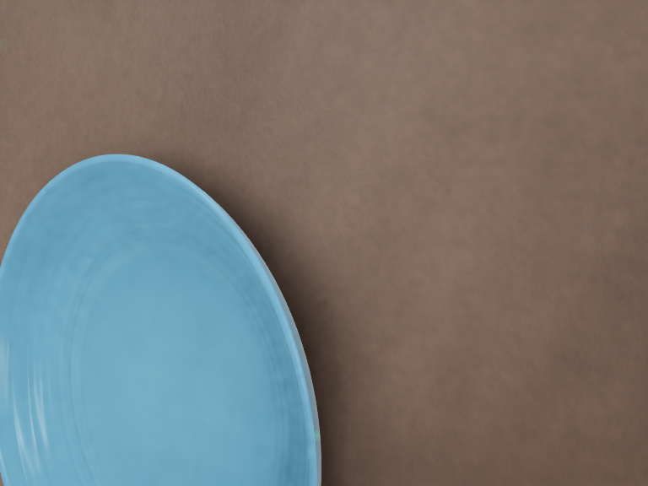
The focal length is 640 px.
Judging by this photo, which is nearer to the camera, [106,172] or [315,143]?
[315,143]

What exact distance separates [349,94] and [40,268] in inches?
6.87

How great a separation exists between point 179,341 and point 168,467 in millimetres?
54

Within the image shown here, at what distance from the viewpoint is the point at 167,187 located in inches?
9.35

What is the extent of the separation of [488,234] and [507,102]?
37 millimetres

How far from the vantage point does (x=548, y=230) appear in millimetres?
172

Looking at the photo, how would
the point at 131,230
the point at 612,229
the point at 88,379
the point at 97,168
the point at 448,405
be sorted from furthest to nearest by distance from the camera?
the point at 88,379
the point at 131,230
the point at 97,168
the point at 448,405
the point at 612,229

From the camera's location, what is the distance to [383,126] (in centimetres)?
20.2

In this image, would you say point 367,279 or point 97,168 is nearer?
point 367,279

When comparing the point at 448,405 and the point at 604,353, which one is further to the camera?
the point at 448,405

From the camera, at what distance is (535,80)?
173mm

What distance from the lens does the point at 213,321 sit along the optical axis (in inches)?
9.69

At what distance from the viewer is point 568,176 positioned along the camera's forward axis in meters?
0.169

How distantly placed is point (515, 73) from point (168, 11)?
153 mm

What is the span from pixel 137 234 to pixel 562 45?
18.0 centimetres

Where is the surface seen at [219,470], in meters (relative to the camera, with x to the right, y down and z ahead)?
(-0.040, 0.087, 0.247)

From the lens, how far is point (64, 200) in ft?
0.896

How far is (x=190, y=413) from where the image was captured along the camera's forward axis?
256 millimetres

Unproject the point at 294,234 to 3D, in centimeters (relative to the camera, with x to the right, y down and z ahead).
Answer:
(-1.1, -0.3, 22.7)

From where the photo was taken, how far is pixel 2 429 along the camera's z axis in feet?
1.002

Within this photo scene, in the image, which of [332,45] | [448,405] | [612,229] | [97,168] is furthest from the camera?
[97,168]

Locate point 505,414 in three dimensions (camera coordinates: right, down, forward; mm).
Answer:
(51, 48, 182)

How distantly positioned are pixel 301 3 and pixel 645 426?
166 mm
